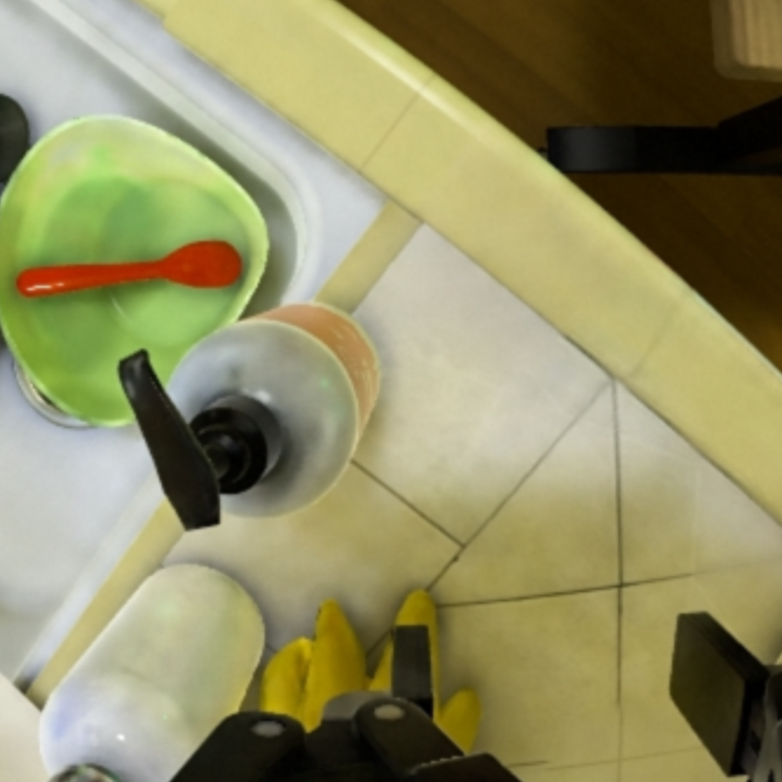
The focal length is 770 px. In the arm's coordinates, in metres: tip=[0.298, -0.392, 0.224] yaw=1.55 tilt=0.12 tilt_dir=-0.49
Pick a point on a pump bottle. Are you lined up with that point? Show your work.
Pump bottle: pixel (331, 382)
Going straight down, the gripper lands at: (488, 438)
Offset right in the image ≈ -0.058 m
Offset up in the image ≈ 0.048 m
Image right, in the arm's axes = (cos(yaw), sin(yaw)) = (cos(1.55), sin(1.55)) = (0.021, 1.000)
Image up, in the arm's axes = (-sin(yaw), cos(yaw)) = (-1.000, 0.021)
Move = offset right · image right + offset up · image up = -0.058 · (0.021, 1.000) + 0.048 · (-1.000, 0.021) = (-0.049, -0.057) m
Target = tip + move = (0.298, -0.392) + (-0.049, -0.057) = (0.249, -0.449) m
Length of the move = √((-0.049)² + (-0.057)²) = 0.075 m
Lined up (within 0.02 m)? 0.075 ≥ 0.02, so no
